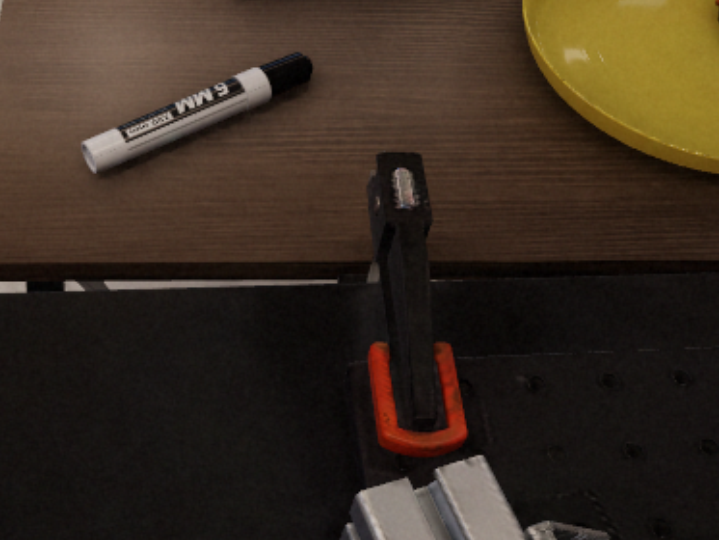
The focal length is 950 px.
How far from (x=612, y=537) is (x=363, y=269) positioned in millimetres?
154

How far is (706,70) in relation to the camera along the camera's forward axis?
1.666 ft

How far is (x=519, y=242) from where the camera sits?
43.7 cm

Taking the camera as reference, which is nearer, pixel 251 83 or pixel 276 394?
pixel 276 394

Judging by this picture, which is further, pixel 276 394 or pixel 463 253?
pixel 463 253

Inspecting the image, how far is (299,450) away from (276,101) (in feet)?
0.659

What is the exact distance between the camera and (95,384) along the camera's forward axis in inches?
13.05

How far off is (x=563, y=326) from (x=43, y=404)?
0.633 ft

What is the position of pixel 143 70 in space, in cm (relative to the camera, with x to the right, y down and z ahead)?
(-10.9, -10.1, 46.9)

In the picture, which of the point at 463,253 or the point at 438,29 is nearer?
the point at 463,253

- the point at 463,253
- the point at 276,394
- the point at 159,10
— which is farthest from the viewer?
the point at 159,10

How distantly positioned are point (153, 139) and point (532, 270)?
180 mm

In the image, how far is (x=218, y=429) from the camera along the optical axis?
0.330m

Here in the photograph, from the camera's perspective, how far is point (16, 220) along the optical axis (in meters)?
0.406

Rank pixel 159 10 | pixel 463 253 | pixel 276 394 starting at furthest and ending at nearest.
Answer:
pixel 159 10 → pixel 463 253 → pixel 276 394

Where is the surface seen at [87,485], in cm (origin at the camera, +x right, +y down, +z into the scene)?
(-9.0, 7.1, 31.1)

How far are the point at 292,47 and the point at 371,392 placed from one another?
0.227 meters

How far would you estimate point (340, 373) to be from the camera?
1.145ft

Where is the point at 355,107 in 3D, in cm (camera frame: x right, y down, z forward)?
(-0.2, -8.1, 47.2)

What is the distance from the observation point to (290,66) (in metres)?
0.460

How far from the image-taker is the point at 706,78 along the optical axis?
504 millimetres

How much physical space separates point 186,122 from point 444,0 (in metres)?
0.176

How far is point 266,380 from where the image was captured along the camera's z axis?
0.343 meters
